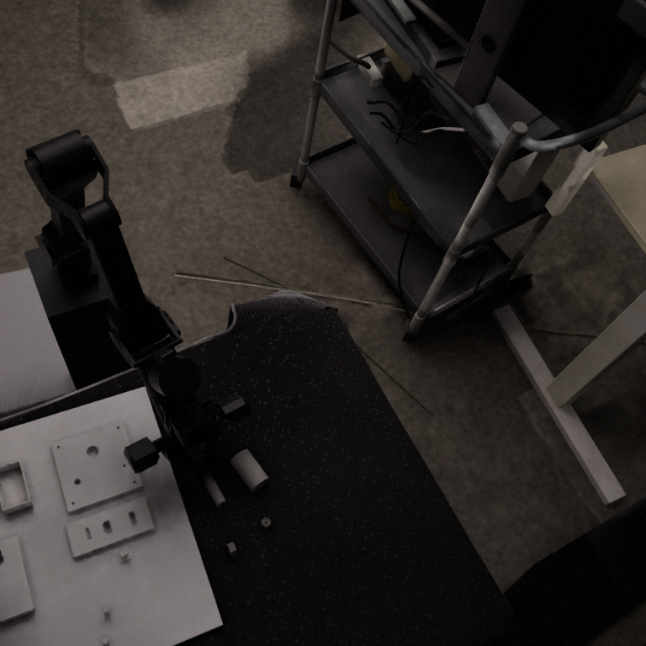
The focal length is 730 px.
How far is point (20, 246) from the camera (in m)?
2.173
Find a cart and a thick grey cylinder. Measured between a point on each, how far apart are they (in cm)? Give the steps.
Cart: at (433, 187), depth ≈ 190.3 cm
Thick grey cylinder: at (252, 468), depth ≈ 111.3 cm
Gap in the image plane ≈ 69.2 cm
Depth gap = 190.3 - 111.3 = 79.0 cm
Distance = √(gap in the image plane² + depth gap²) = √(69.2² + 79.0²) = 105.0 cm
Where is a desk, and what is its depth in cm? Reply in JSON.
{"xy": [588, 368], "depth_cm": 194.3}
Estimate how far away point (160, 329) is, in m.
1.022
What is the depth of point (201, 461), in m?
1.140
